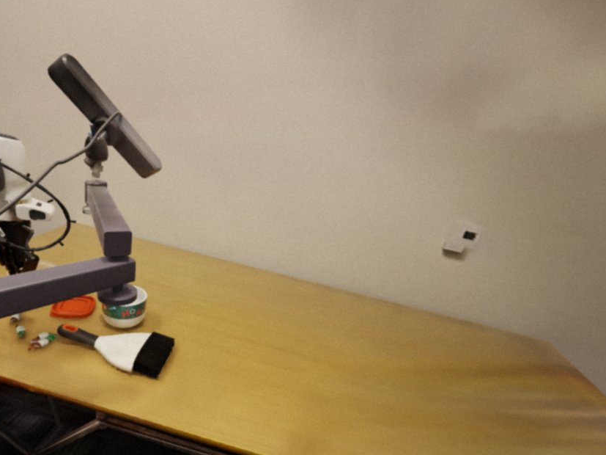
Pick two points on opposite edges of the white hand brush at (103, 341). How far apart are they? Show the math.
Real size: about 28.6 cm
Endpoints: (57, 329), (167, 358)
Size in pixels = sqrt((167 - 57)^2 + (358 - 329)^2) = 114 px
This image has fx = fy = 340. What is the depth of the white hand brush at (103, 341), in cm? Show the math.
Depth = focal length * real size / size in pixels = 340 * 28.6 / 114 = 85.3 cm
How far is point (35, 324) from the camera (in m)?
0.915
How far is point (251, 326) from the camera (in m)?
1.101
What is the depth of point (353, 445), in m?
0.757
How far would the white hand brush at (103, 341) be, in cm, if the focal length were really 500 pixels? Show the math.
Depth = focal length * real size / size in pixels = 500 * 28.6 / 114 = 125.4 cm
